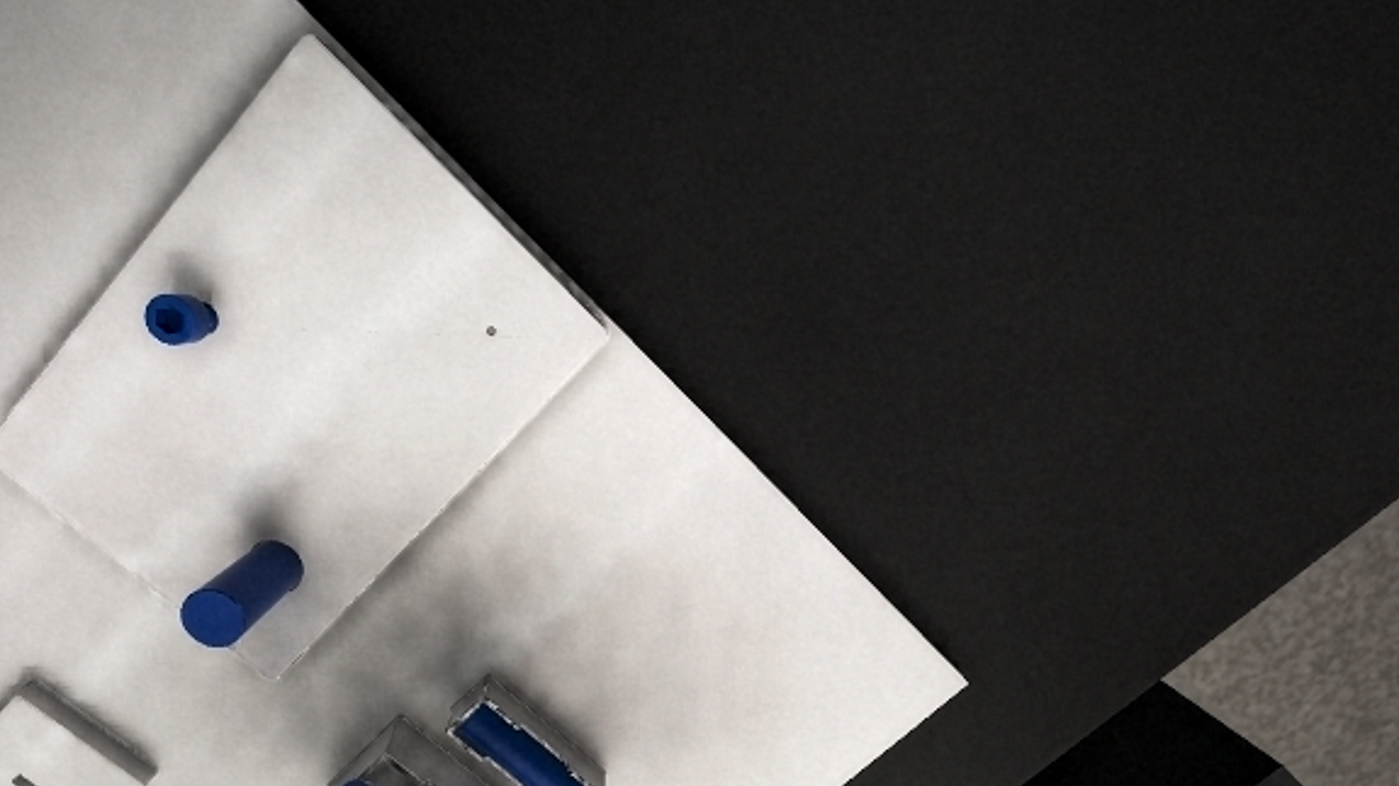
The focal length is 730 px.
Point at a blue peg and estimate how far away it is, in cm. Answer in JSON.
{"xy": [232, 599], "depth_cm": 18.1}
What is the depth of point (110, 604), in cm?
23.4
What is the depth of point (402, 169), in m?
0.19
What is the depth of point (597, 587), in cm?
23.4
